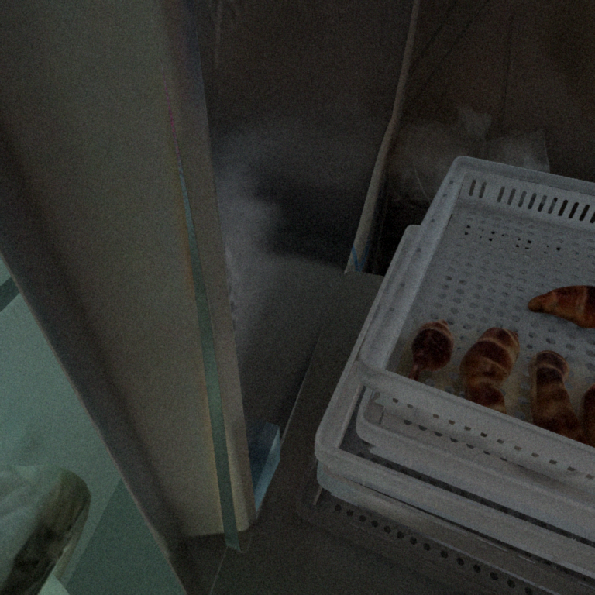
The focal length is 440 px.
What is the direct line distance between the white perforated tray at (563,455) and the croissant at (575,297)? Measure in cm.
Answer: Around 19.9 centimeters.
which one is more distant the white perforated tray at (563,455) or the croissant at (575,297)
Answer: The croissant sits farther back.
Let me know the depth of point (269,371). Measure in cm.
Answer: I'd estimate 45.6 centimeters.
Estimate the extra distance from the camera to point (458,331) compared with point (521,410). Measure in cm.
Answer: Depth difference is 6.9 centimeters.
